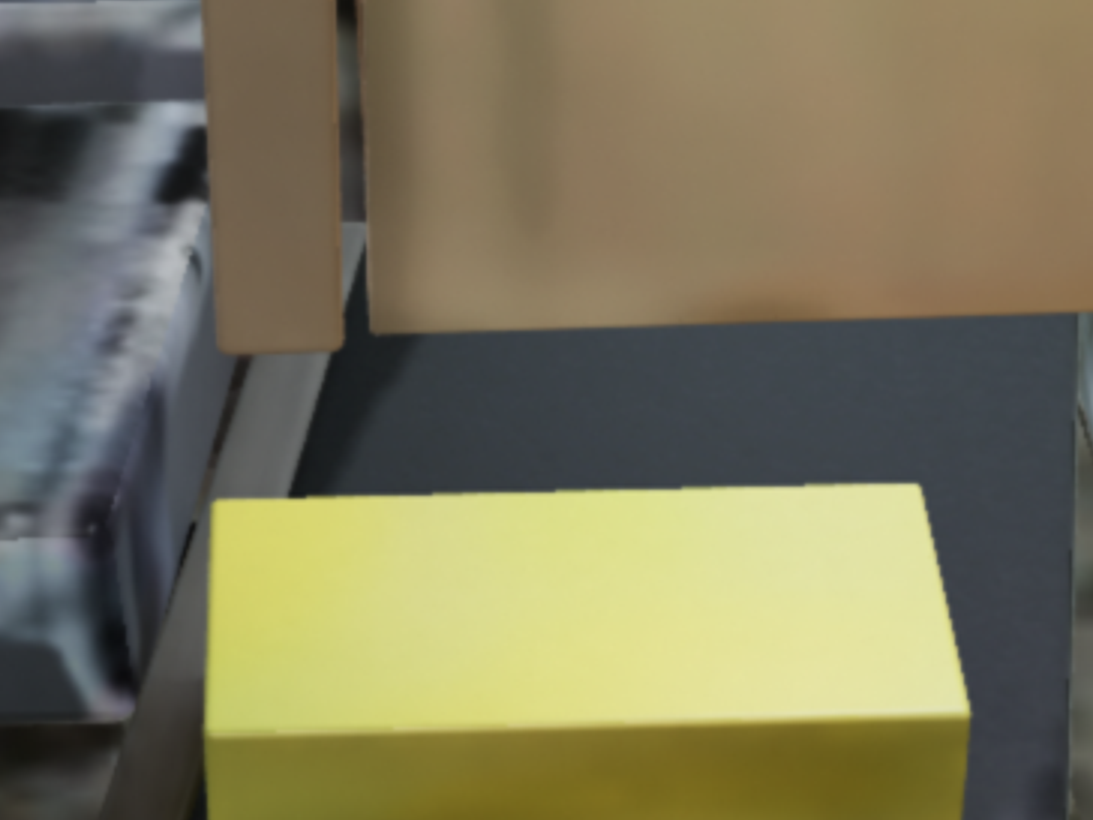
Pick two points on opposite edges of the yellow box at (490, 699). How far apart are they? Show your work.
Physical size ~ 17.2 cm
Opposite edges: (204, 706), (963, 688)
Size in pixels = sqrt((963 - 204)**2 + (706 - 688)**2) = 759 px
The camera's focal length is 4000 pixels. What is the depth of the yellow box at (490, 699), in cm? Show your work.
Depth = focal length * physical size / size in pixels = 4000 * 17.2 / 759 = 90.6 cm
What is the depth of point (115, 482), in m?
1.386
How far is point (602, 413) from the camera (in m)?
1.099
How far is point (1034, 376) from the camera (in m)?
1.113
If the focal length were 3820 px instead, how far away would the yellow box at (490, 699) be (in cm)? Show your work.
Depth = focal length * physical size / size in pixels = 3820 * 17.2 / 759 = 86.6 cm
